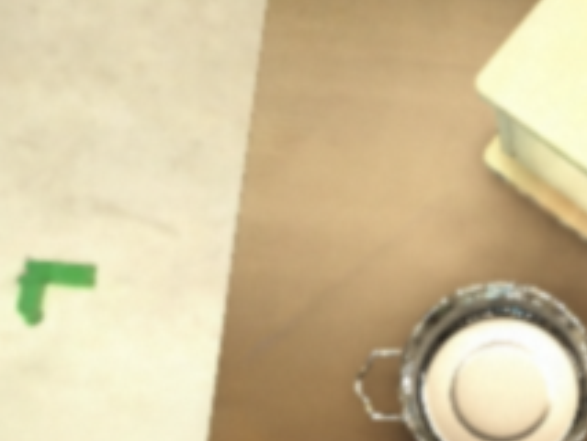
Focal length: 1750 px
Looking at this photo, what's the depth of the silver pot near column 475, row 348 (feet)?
3.0 ft.
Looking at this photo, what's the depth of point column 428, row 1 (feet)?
3.2 ft.
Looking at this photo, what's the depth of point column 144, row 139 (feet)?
5.7 ft.
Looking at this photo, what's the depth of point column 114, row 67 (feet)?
5.8 ft.
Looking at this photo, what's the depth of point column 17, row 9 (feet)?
6.0 ft.
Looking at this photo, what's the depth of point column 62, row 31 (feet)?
5.9 ft.
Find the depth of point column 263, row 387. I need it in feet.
3.0 ft.
